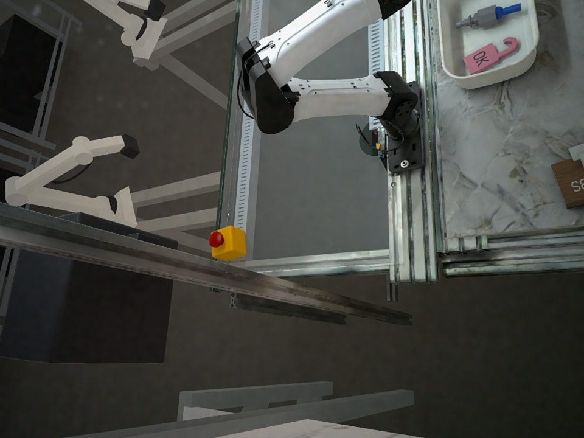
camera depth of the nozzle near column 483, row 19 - 862 millimeters
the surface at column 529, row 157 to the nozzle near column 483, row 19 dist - 301 millimeters
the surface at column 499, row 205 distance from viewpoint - 783 millimeters
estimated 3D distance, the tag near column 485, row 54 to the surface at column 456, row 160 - 221 millimeters
